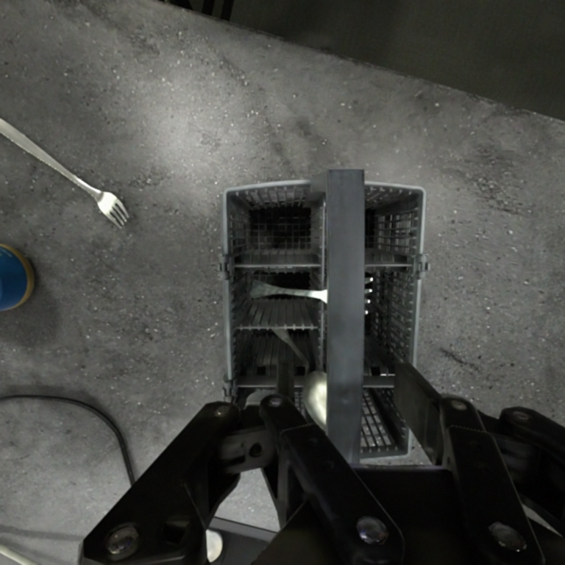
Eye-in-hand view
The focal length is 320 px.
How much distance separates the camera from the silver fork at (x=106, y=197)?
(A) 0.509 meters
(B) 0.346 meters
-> B
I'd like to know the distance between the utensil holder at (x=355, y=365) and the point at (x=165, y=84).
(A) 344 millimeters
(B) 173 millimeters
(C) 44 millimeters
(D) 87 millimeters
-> A
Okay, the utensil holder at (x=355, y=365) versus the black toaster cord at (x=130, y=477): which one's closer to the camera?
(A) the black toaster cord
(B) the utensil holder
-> B
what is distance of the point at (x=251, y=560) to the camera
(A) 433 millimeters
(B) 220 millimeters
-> A
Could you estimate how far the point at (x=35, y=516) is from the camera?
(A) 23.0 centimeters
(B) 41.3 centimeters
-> B
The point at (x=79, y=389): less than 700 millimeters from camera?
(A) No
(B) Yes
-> B
